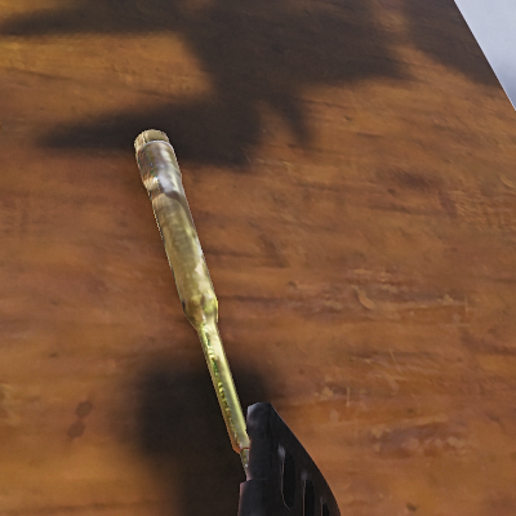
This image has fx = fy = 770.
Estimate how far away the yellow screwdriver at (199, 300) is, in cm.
24.9
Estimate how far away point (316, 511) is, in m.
0.086
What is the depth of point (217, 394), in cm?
24.2
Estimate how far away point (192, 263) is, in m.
0.263
